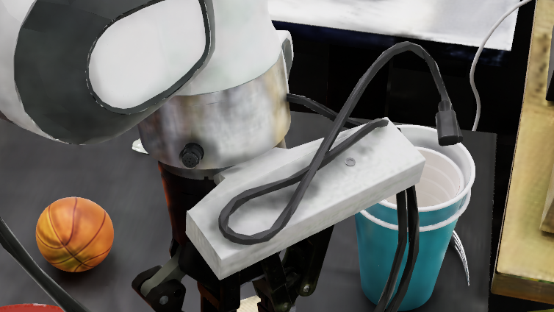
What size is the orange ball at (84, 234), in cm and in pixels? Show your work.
True size: about 6.4 cm
Opposite edges: (36, 234), (113, 234)
Size in pixels = 113 - 36 = 77 px
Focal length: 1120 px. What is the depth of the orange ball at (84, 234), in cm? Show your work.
Depth = focal length * true size / size in pixels = 1120 * 6.4 / 77 = 93.1 cm
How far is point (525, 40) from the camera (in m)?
2.410
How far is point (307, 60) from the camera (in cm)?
235.8
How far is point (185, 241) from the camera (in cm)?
66.2
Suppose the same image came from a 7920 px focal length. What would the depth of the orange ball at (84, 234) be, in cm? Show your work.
Depth = focal length * true size / size in pixels = 7920 * 6.4 / 77 = 658.3 cm
